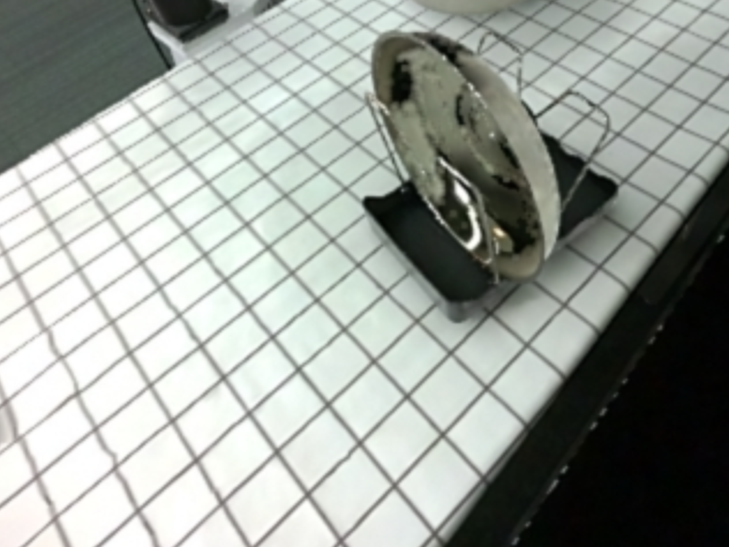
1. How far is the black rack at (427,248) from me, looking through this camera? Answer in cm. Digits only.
50.6
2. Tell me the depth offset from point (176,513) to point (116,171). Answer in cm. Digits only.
19.0
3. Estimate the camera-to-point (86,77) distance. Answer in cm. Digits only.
201.2
